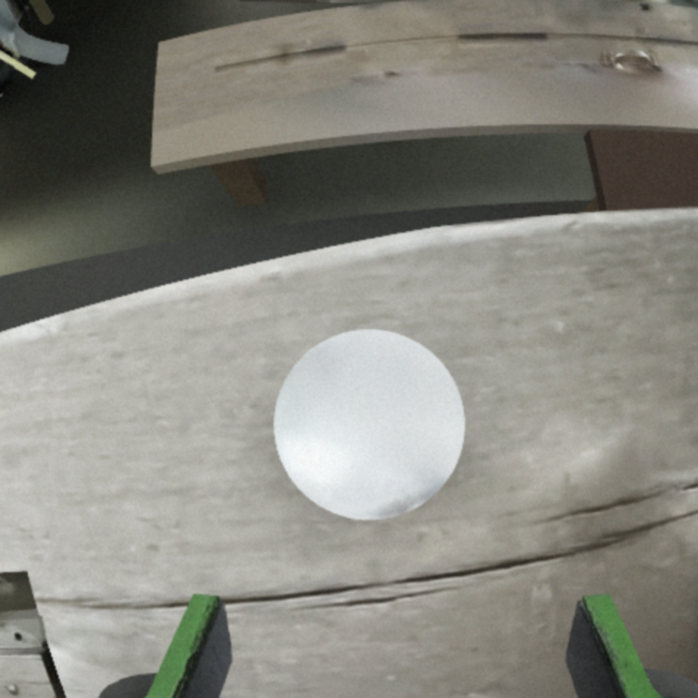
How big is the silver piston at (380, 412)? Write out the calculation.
Real size ~ 6.9 cm
Endpoints: (302, 491), (436, 357)
Size in the image = sqrt((436 - 302)**2 + (491 - 357)**2) = 190 px
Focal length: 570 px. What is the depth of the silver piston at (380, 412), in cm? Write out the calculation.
Depth = focal length * real size / size in the image = 570 * 6.9 / 190 = 20.7 cm
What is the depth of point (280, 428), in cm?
20.1
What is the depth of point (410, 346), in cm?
20.4
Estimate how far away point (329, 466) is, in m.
0.197
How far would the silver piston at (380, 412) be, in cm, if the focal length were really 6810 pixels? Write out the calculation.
Depth = focal length * real size / size in the image = 6810 * 6.9 / 190 = 247.3 cm
